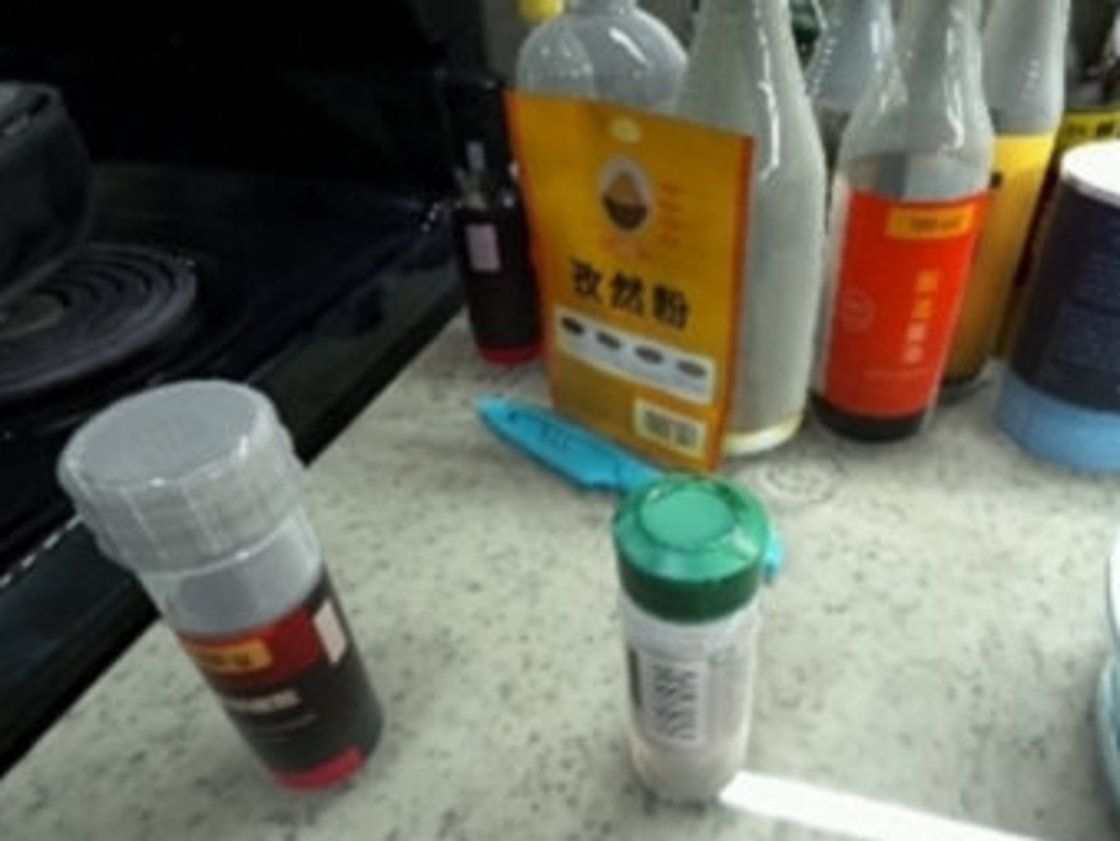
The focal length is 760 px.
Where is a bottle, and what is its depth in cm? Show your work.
Pixel: (889, 144)
Endpoints: (835, 167), (986, 198)
Apparent size = sqrt((986 - 835)^2 + (198 - 167)^2) = 154 px
True size ≈ 6.6 cm
Depth = focal length * true size / apparent size = 760 * 6.6 / 154 = 32.6 cm
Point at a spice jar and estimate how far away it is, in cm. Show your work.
Pixel: (710, 720)
Endpoints: (626, 694), (752, 697)
Apparent size = sqrt((752 - 626)^2 + (697 - 694)^2) = 126 px
True size ≈ 3.7 cm
Depth = focal length * true size / apparent size = 760 * 3.7 / 126 = 22.3 cm
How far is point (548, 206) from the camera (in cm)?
34.8
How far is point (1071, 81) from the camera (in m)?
0.369
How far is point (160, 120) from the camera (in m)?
0.529
